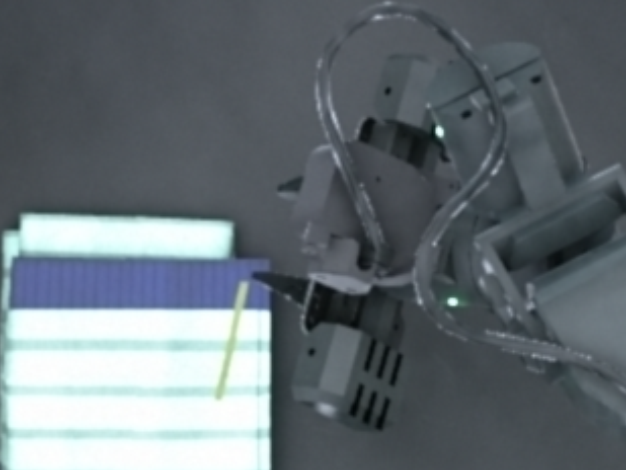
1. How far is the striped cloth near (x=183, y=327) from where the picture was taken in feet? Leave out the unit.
4.5
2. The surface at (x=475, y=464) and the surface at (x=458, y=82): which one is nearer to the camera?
surface at (x=458, y=82)
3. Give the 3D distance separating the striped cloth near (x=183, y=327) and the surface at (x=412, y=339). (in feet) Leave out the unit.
0.5
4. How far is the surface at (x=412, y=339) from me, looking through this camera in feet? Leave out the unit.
4.6
